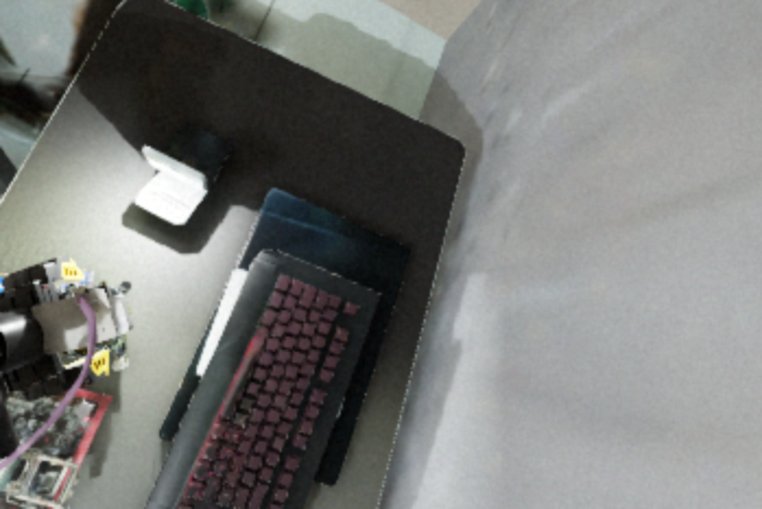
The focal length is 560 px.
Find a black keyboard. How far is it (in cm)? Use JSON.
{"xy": [239, 411], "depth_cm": 71.6}
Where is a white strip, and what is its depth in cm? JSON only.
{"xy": [236, 278], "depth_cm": 78.9}
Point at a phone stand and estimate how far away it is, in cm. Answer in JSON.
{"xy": [169, 191], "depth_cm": 74.3}
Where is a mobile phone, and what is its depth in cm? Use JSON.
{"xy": [156, 158], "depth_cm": 64.3}
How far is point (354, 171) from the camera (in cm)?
94.2
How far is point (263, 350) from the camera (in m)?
0.745
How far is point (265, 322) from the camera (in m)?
0.747
